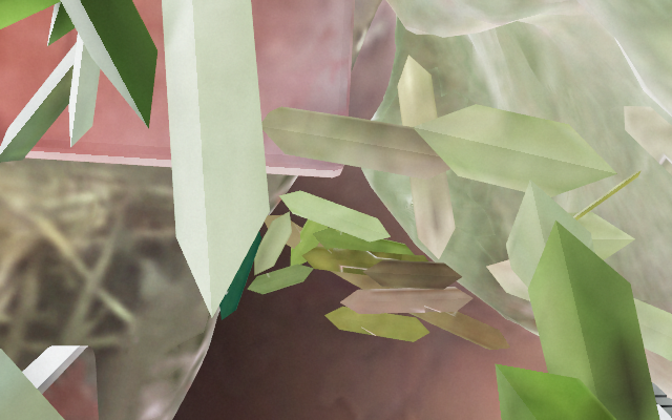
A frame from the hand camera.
What distance is the point at (516, 110) from the camera at? I need it in inches. Answer in a sentence. -> Relative to the camera, the point at (516, 110) sits at a depth of 14.0 inches.
I need the depth offset of the point at (666, 217) relative to the point at (406, 164), please. I need it in inches. Answer in a sentence. -> The depth offset of the point at (666, 217) relative to the point at (406, 164) is 1.4 inches.
What's the 3D distance the point at (406, 164) to the point at (280, 245)? I need it in inches. Answer in a sentence. -> The distance from the point at (406, 164) to the point at (280, 245) is 9.3 inches.
Figure out whether the point at (460, 257) or the point at (571, 246) is nearer the camera. Answer in a sentence. -> Checking the point at (571, 246) against the point at (460, 257), the one with less depth is the point at (571, 246).
